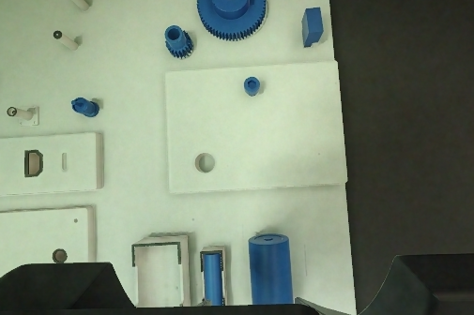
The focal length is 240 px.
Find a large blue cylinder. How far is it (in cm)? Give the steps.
Location: (267, 262)
Edge pixels: (249, 270), (290, 267)
Span in pixels = sqrt((290 - 249)**2 + (270 - 267)**2) = 41 px
Physical span ~ 3.2 cm
Depth = focal length * physical span / span in pixels = 240 * 3.2 / 41 = 18.7 cm
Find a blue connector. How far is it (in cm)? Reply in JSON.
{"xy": [316, 30], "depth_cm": 19.2}
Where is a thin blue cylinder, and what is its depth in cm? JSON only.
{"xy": [213, 286], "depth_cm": 19.1}
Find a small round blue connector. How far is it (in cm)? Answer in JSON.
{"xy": [82, 102], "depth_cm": 20.4}
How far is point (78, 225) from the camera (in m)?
0.201
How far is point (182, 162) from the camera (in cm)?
19.9
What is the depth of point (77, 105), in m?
0.198
